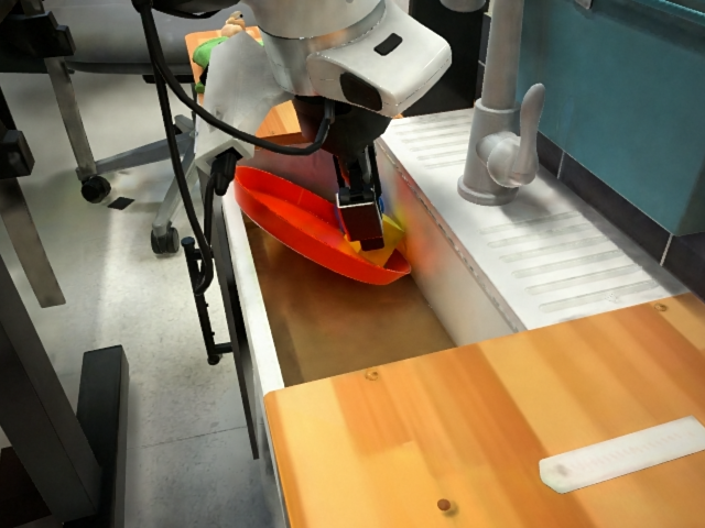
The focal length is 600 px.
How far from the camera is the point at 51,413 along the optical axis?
698mm

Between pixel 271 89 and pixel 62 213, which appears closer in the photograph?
pixel 271 89

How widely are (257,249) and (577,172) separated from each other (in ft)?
1.00

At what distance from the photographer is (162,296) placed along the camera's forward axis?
4.281ft

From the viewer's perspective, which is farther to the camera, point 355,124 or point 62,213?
point 62,213

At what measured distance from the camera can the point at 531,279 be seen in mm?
402

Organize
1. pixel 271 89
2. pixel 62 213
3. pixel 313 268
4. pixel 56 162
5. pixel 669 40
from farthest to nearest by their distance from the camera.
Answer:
pixel 56 162 → pixel 62 213 → pixel 313 268 → pixel 271 89 → pixel 669 40

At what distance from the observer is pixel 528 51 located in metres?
0.45

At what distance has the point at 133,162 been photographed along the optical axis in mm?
1588

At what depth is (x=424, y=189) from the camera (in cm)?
50.2

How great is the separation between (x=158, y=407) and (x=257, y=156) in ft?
2.07

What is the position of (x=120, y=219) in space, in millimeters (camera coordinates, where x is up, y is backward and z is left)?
(116, -1562, 604)

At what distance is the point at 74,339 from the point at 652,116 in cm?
115.0

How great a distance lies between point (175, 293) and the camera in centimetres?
131.3

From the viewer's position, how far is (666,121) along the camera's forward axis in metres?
0.33

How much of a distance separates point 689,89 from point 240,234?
32.0 centimetres

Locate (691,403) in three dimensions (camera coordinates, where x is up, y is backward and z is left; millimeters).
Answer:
(-74, -314, -180)
